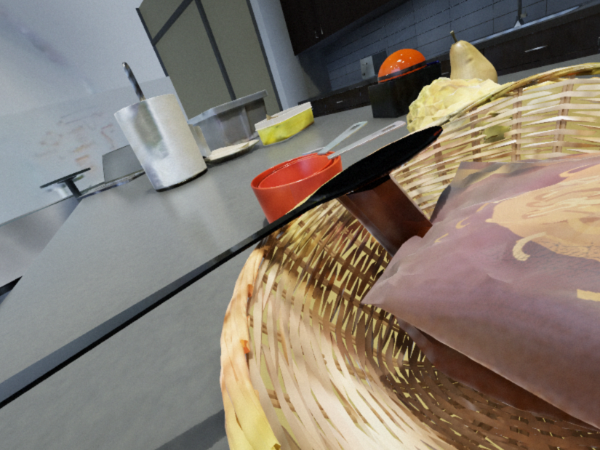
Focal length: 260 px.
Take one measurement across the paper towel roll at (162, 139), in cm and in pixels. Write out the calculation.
Real span ≈ 17.8 cm
Edge pixels: (135, 154), (191, 124)
Apparent span = √((191 - 135)² + (154 - 124)²) = 64 px
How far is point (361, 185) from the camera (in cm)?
10.2
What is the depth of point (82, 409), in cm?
14.7
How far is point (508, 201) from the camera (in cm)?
7.0
